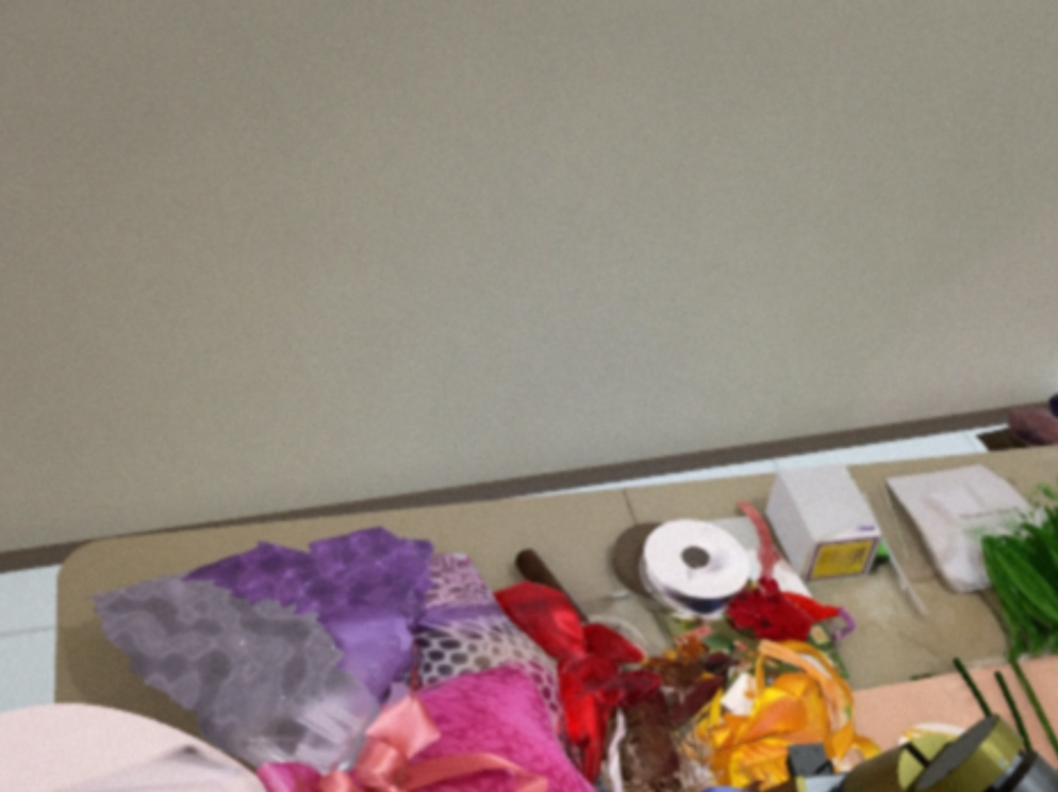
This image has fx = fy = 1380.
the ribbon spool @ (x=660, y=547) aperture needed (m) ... 0.1
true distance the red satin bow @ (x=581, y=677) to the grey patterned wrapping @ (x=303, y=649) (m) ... 0.3
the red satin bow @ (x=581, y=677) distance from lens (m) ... 1.3
